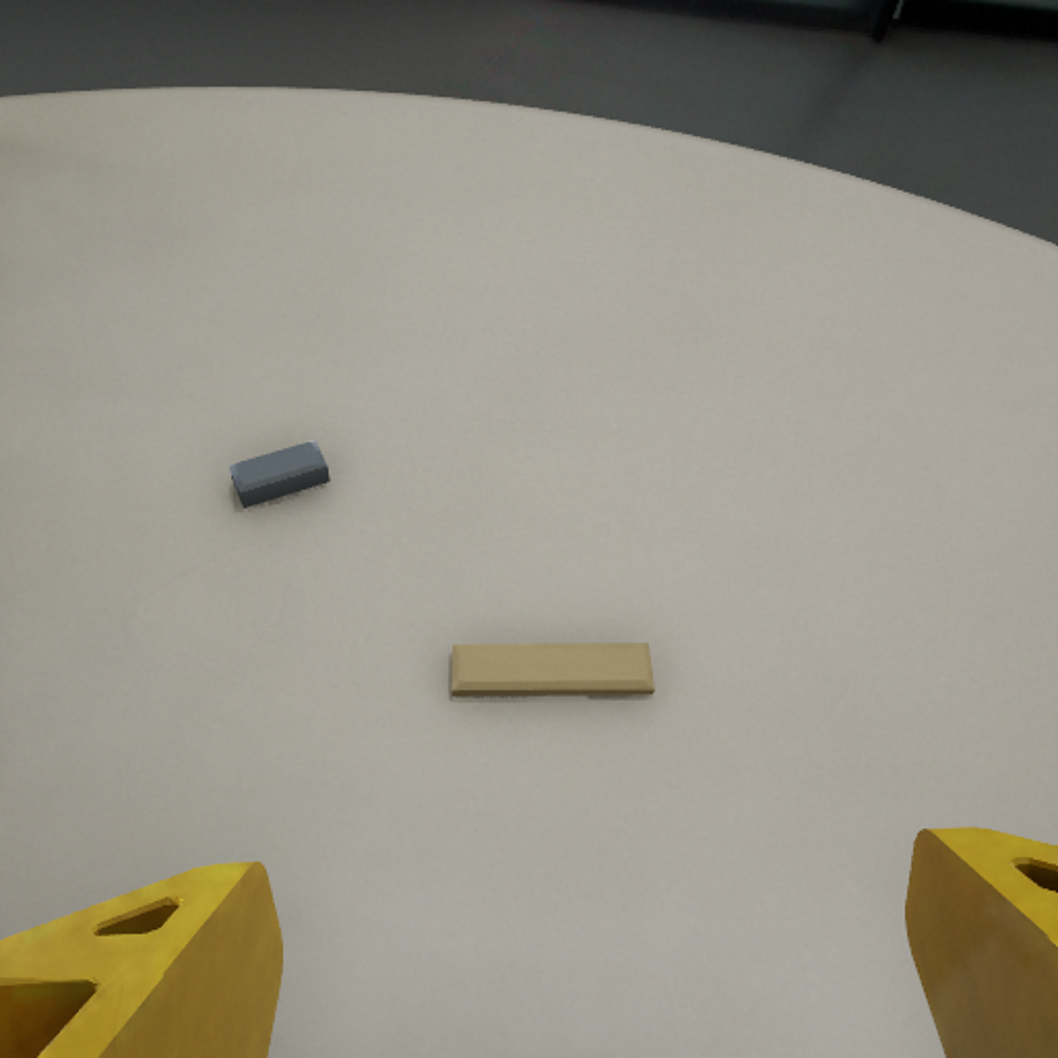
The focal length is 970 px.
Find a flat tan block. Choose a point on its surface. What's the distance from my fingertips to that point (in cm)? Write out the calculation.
Where the fingertips would meet: pixel (584, 887), depth: about 9.2 cm
Flat tan block: pixel (602, 678), depth: about 19.6 cm
Forward = object depth - fingertip depth = 19.6 - 9.2 = 10.4 cm
Right of the fingertips: about 1.0 cm
Down from the fingertips: about -0.4 cm
Straight-line distance = sqrt(forward^2 + right^2 + down^2) = sqrt(10.4^2 + 1.0^2 + (-0.4)^2) = 10.5 cm
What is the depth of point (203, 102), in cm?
33.3
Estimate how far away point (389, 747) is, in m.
0.189
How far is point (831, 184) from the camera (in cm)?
32.2
